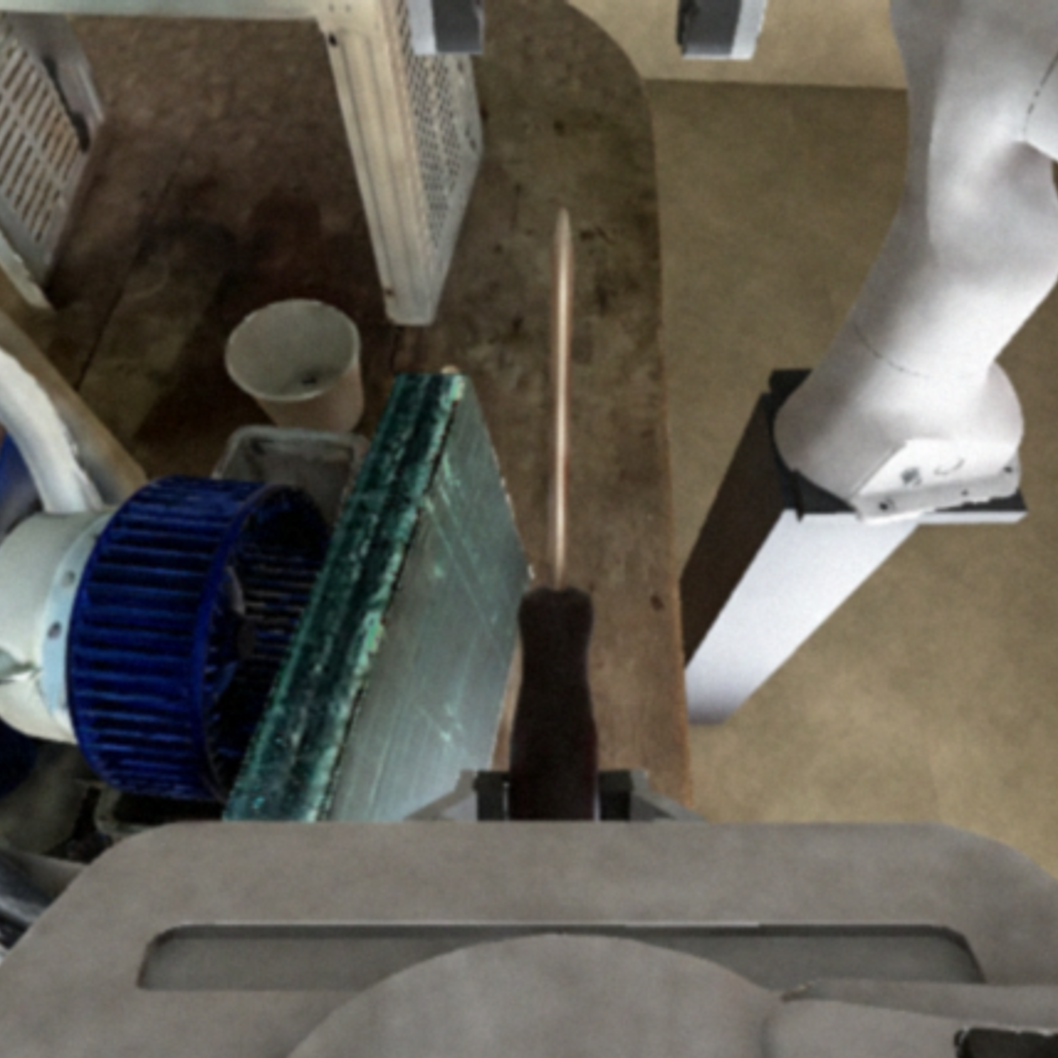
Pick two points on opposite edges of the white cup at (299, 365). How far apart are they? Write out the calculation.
Actual span: about 11.5 cm
Edge pixels: (227, 365), (358, 365)
Apparent span = 358 - 227 = 131 px
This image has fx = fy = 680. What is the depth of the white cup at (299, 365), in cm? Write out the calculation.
Distance from the camera = focal length * actual span / apparent span = 680 * 11.5 / 131 = 59.7 cm
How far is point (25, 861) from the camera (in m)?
0.33
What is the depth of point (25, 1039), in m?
0.10
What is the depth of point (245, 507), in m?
0.33
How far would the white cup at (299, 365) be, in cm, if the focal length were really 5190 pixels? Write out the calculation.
Distance from the camera = focal length * actual span / apparent span = 5190 * 11.5 / 131 = 455.6 cm
